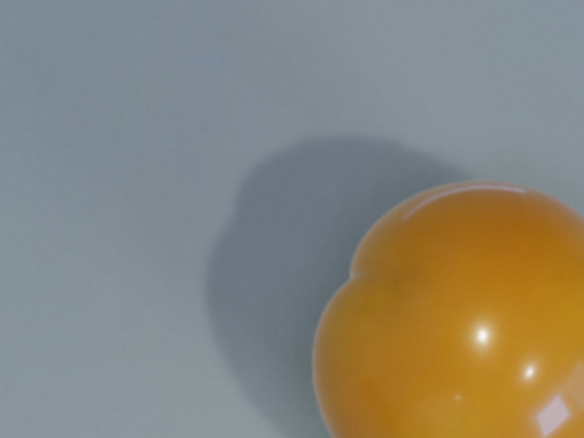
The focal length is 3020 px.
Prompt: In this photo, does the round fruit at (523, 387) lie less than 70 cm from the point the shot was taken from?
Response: yes

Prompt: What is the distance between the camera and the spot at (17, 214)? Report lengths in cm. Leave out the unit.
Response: 58

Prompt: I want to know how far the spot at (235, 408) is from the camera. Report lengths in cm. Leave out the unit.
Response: 57

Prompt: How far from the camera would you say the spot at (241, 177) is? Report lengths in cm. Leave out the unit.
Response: 58

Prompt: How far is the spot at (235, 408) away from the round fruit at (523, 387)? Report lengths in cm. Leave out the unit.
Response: 7

